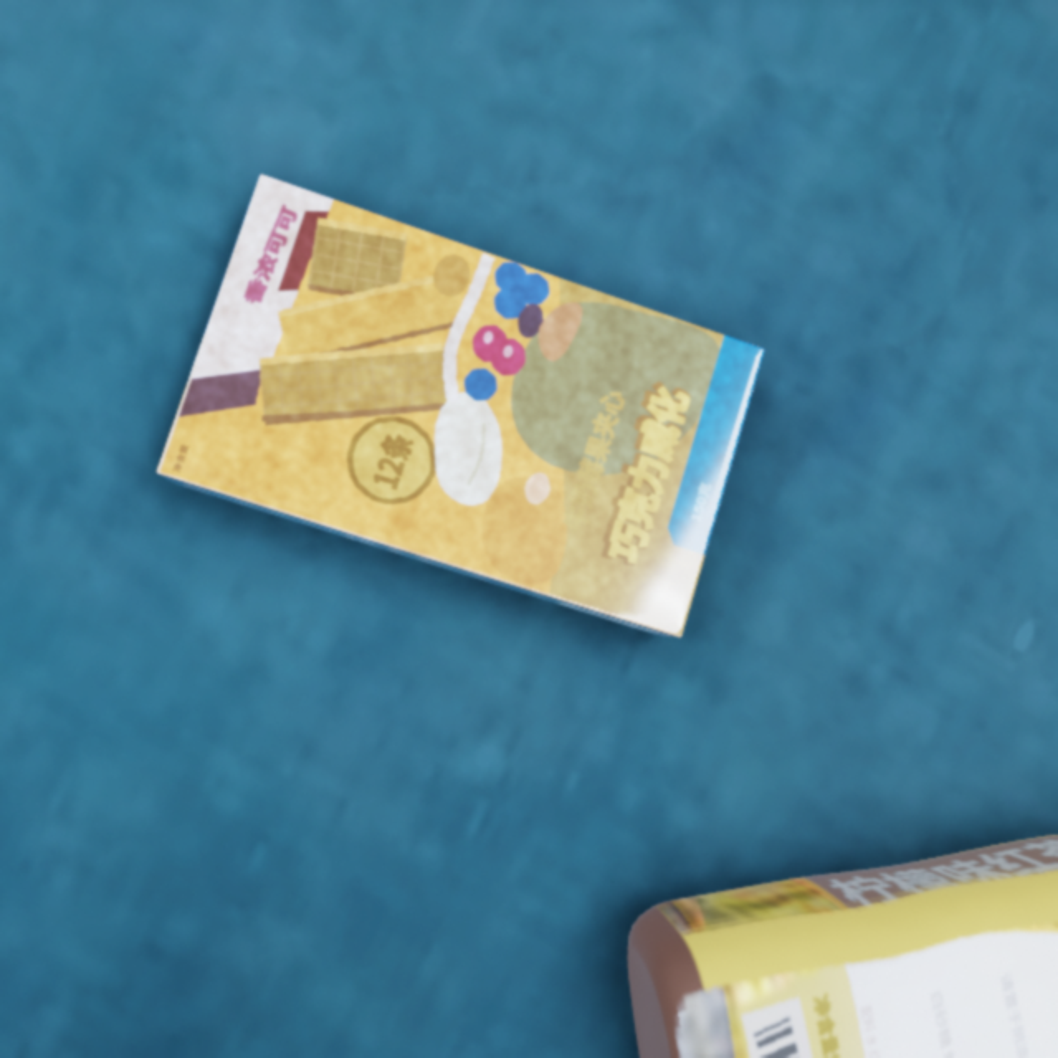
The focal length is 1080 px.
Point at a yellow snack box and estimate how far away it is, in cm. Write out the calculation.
Position in the image: (301, 343)
Edges: (206, 324), (720, 502)
Apparent span = √((720 - 206)² + (502 - 324)²) = 544 px
True span ≈ 15.1 cm
Distance from the camera = focal length · true span / apparent span = 1080 · 15.1 / 544 = 30.0 cm
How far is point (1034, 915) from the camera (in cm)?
28.0
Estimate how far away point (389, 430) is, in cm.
29.7
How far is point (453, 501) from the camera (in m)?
0.298
